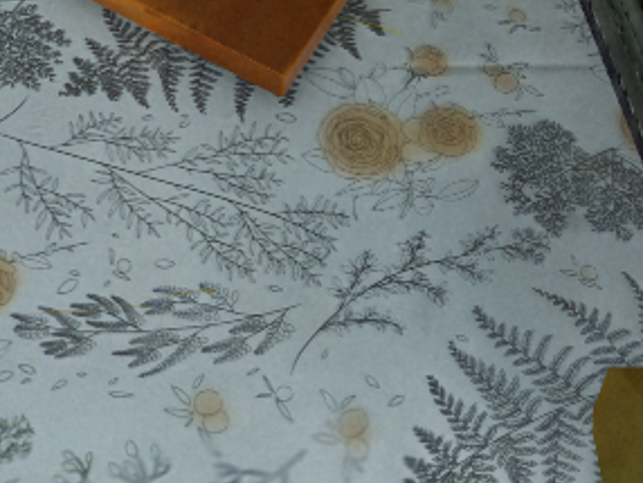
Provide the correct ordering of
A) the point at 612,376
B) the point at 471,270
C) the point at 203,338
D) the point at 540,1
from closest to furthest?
the point at 612,376
the point at 203,338
the point at 471,270
the point at 540,1

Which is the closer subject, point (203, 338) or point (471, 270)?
point (203, 338)

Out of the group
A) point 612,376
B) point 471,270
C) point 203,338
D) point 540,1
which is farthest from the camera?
point 540,1

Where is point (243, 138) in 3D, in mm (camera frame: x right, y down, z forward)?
(-35, -47, 370)

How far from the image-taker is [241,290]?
341mm

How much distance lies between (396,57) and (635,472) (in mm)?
319

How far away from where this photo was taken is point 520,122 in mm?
391

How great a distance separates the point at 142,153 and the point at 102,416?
0.382ft

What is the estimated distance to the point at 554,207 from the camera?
37.4 cm

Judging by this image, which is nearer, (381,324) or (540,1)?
(381,324)

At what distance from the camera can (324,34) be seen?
39.8 cm

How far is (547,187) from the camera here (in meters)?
0.378

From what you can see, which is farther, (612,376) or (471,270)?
(471,270)

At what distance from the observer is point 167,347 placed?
328mm

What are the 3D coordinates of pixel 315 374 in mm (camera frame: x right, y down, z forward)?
(-2, 54, 331)

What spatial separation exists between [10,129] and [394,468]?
22.0 cm

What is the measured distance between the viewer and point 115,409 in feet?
1.038

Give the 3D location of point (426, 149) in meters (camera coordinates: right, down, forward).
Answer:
(0.049, -0.043, 0.379)

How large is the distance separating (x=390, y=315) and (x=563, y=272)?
0.082 meters

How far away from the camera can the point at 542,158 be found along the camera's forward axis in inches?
15.12

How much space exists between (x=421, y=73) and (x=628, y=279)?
0.449 feet

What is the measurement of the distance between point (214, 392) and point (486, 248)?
0.135m

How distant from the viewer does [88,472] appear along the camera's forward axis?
1.005 feet
